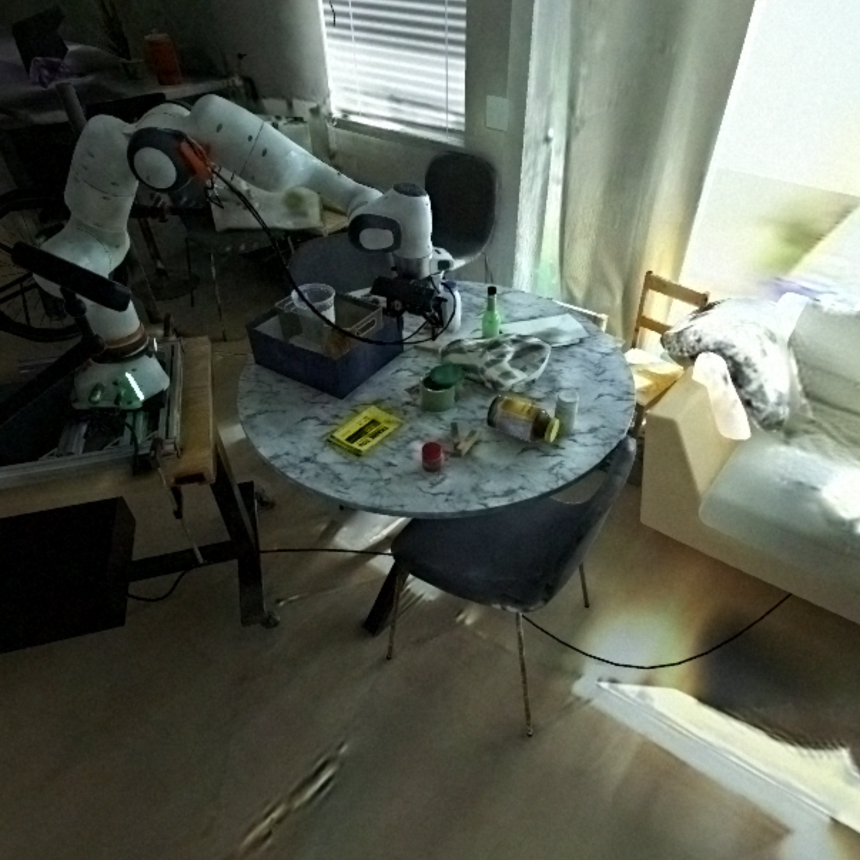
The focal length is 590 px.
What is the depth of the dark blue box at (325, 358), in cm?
152.0
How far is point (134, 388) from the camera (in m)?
1.41
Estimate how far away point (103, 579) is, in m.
1.67
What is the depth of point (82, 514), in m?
1.85
